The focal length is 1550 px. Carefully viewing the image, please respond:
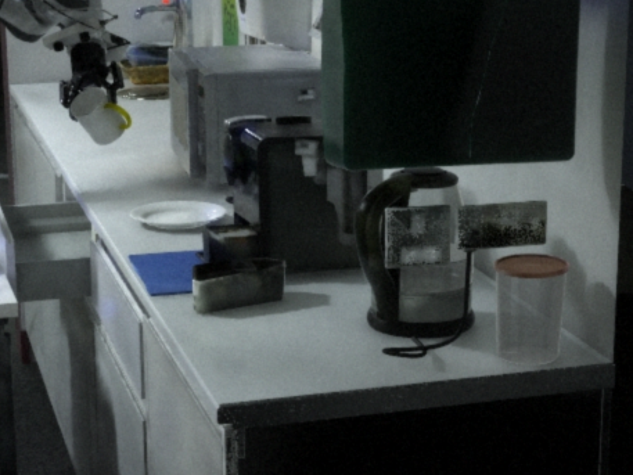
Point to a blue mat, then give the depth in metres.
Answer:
[168,267], 2.692 metres

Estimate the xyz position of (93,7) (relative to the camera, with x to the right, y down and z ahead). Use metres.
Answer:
(-0.487, -0.502, 3.381)

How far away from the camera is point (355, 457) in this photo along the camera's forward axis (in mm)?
2127

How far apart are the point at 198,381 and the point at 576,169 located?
2.072 ft

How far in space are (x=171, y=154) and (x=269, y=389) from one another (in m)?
1.647

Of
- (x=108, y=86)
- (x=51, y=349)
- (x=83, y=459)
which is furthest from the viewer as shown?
(x=51, y=349)

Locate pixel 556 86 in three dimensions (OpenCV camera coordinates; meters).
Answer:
(0.320, -0.202, 2.071)

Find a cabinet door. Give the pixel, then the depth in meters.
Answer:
(79, 374), 3.548 meters

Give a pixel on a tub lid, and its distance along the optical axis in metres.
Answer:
(546, 266), 2.205 metres

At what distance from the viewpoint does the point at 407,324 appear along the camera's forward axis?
232.5 cm

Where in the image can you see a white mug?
(108, 122)

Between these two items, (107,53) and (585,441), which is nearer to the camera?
(585,441)

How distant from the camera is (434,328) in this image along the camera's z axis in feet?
7.615

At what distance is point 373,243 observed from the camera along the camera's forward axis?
7.432 feet

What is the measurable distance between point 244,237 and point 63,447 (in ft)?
6.057

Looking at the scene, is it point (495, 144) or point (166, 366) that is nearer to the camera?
point (495, 144)

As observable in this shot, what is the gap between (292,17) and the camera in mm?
3542

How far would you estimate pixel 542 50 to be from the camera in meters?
2.054

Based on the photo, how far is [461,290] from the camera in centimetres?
233.4

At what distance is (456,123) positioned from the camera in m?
2.046

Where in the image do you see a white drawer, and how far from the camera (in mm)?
(119, 324), 2884 mm

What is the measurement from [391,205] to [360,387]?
12.45 inches
